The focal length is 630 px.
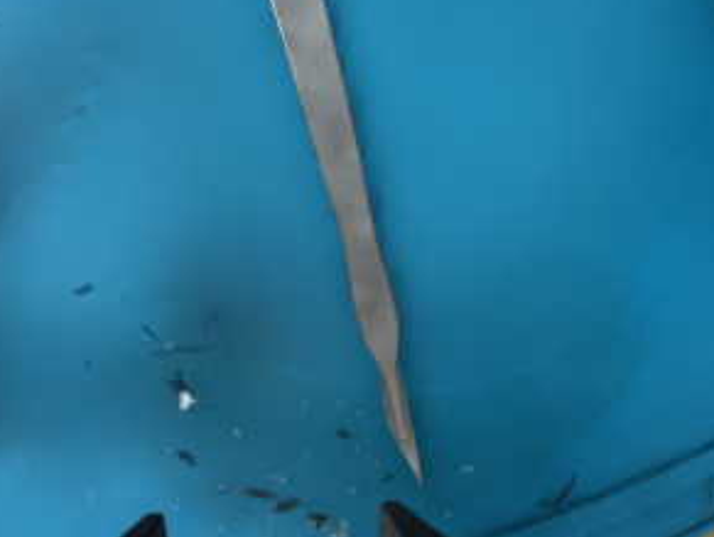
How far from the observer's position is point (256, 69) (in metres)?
0.126

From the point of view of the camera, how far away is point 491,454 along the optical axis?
0.547ft

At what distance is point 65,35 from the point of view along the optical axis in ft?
0.380

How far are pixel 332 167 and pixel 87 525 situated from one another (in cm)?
11.8

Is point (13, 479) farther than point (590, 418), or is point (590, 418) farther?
point (590, 418)

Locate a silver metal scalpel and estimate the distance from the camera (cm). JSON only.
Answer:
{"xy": [303, 60], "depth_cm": 12.4}

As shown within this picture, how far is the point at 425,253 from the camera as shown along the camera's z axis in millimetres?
145

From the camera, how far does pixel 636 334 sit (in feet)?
0.534

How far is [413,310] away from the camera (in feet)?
0.487

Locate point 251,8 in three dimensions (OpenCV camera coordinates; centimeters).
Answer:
(-2.1, -5.4, 12.1)

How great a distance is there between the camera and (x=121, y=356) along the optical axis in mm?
140

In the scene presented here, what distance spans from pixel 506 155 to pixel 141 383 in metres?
0.101

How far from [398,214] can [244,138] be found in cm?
3.8

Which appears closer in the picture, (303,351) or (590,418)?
(303,351)

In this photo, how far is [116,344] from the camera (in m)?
0.139

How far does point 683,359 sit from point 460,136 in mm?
98

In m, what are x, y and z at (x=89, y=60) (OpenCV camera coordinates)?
(-0.055, -0.044, 0.119)
